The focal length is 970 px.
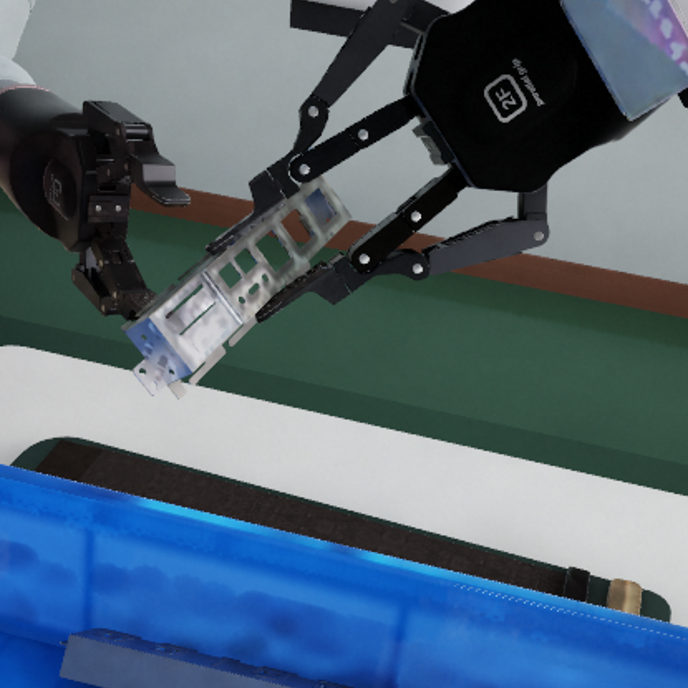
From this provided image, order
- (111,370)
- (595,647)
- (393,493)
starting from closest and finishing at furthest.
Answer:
(595,647) < (393,493) < (111,370)

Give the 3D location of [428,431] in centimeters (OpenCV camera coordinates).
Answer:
(19.0, 19.8, 216.7)

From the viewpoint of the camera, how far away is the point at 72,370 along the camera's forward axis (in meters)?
1.11

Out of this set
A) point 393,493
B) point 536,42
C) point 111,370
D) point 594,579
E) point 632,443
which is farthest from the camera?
point 632,443

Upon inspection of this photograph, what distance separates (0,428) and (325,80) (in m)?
0.74

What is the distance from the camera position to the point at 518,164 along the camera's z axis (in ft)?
1.26

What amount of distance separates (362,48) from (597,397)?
2.08 meters

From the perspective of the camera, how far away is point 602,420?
227.0 centimetres

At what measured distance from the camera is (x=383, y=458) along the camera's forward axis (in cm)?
102.4

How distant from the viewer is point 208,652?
385 mm

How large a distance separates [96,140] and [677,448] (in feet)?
6.13

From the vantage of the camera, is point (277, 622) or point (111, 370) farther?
point (111, 370)

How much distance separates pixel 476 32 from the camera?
0.37m

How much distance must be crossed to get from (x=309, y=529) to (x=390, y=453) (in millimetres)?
184

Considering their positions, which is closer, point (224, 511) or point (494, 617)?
point (494, 617)

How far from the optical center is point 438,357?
2.44 meters

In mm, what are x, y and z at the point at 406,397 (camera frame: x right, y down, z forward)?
(148, 126, 2278)

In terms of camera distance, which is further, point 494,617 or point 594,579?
point 594,579

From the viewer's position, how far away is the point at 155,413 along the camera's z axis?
3.461ft

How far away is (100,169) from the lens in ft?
1.94

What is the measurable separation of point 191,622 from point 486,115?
0.23 m

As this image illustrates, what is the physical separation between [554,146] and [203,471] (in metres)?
0.63

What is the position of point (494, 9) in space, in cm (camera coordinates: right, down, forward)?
(5.6, -12.4, 37.1)
